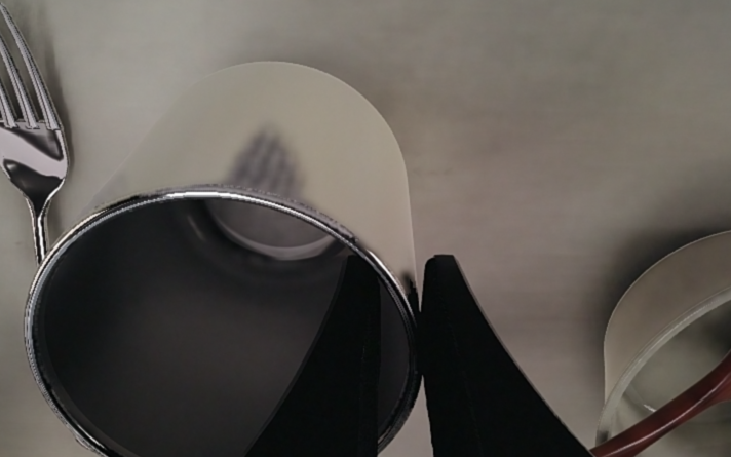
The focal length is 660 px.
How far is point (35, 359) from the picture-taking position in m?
0.11

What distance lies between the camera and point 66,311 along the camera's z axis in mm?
118

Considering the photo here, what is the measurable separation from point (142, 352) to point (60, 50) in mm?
113

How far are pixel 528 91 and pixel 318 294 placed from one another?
95mm

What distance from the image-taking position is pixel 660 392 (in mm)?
265

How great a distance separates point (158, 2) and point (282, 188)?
0.13 meters

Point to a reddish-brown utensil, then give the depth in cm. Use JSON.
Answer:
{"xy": [719, 381], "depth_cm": 22.1}

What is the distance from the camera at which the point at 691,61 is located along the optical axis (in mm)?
207

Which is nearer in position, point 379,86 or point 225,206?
point 225,206

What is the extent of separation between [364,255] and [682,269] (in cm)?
15.8

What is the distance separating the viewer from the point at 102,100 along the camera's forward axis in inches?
8.29

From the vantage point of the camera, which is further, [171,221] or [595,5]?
[595,5]

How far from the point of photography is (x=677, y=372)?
26.0cm

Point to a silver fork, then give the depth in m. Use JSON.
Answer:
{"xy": [38, 172], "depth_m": 0.220}

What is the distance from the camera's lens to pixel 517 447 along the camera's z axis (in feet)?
0.26

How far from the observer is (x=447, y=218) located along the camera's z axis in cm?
23.3

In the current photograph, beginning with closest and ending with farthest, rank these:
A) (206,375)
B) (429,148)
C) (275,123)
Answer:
1. (275,123)
2. (206,375)
3. (429,148)

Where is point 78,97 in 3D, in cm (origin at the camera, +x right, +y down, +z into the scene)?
(-9.2, -4.2, 21.0)

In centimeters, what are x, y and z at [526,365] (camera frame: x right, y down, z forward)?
(6.5, 5.6, 26.7)
